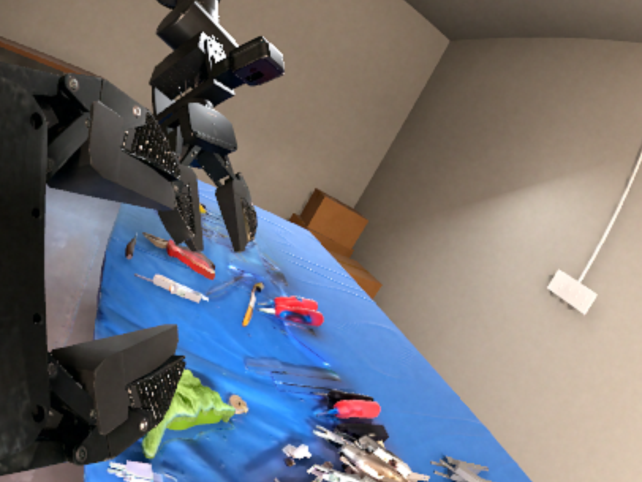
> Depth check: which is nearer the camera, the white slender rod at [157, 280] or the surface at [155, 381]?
the surface at [155, 381]
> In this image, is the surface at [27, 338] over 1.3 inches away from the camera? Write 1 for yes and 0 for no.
1
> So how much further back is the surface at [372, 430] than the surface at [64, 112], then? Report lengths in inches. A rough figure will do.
15 inches
